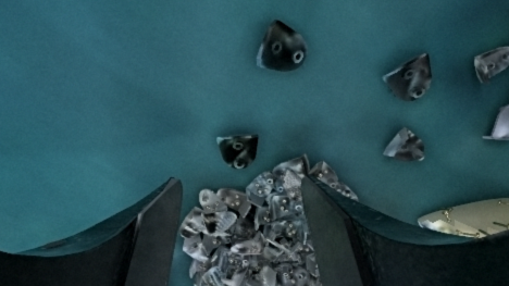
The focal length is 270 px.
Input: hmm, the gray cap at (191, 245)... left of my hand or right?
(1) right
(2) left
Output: (2)
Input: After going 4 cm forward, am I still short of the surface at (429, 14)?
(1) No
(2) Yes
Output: (2)
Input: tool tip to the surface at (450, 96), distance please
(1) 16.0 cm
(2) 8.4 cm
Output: (1)
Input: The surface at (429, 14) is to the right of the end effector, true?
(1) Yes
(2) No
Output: (1)
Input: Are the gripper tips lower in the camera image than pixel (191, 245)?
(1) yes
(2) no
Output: (2)
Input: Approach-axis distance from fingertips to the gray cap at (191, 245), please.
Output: 0.6 cm
